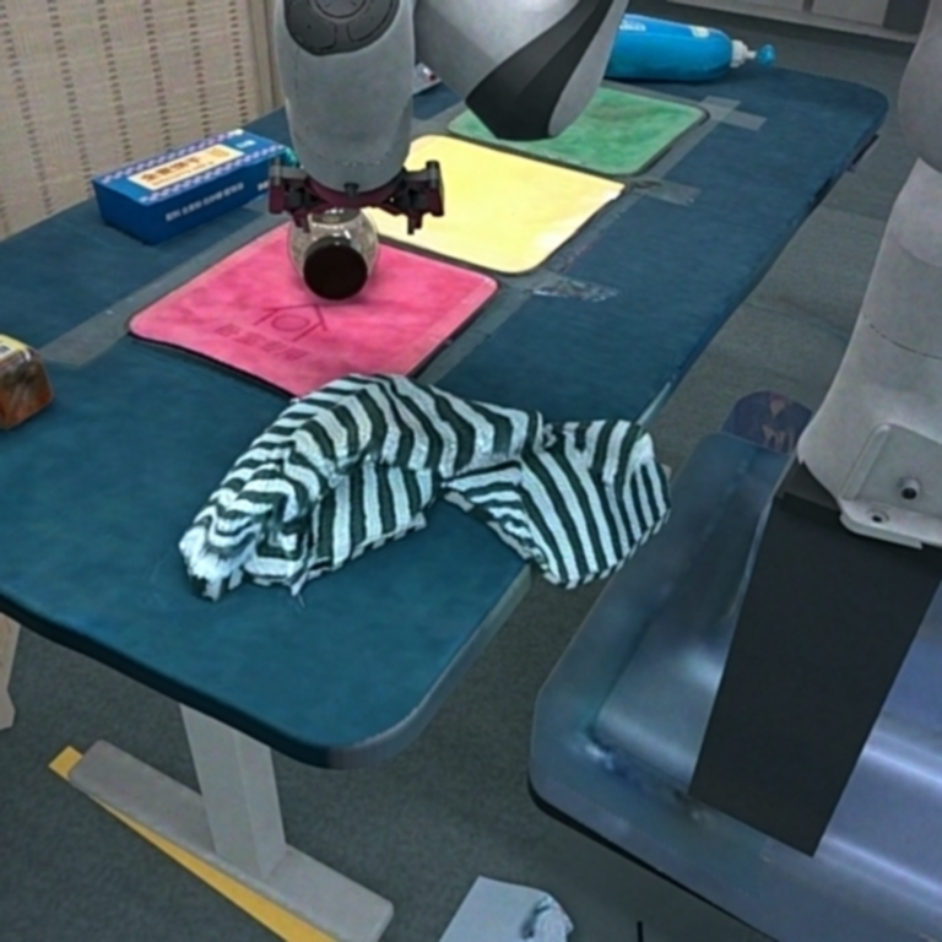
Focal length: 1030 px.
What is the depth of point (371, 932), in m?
1.275
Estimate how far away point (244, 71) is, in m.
1.658
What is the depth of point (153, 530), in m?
0.790
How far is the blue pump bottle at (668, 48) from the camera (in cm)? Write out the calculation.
Physical size ≈ 8.3 cm
Edge pixels: (667, 78), (670, 22)
Apparent size = sqrt((670 - 667)^2 + (78 - 22)^2) = 56 px
Depth = focal length * physical size / apparent size = 1030 * 8.3 / 56 = 152.7 cm
